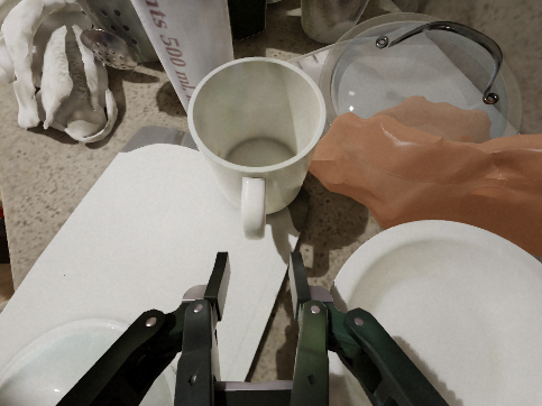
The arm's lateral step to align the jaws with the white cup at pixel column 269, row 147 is 1 cm to the right.
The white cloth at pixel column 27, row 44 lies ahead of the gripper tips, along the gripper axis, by 18 cm.
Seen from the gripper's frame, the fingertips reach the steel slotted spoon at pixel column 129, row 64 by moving 18 cm to the left, 14 cm up and 22 cm forward.
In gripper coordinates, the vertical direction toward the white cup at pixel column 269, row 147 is up.
